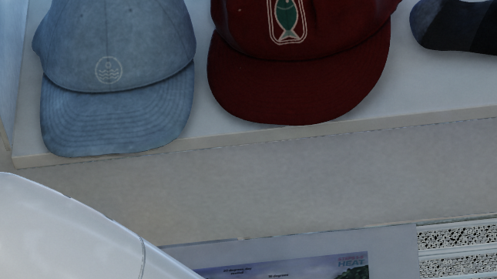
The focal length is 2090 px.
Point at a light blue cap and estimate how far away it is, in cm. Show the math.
Position in the image: (88, 54)
Endpoints: (42, 78), (193, 78)
Size in the image = 193 − 42 = 151 px
True size ≈ 15.9 cm
Depth = focal length × true size / size in the image = 2090 × 15.9 / 151 = 220.1 cm
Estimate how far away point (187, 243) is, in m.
2.21
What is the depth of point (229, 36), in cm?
210.8
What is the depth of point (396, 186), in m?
2.15
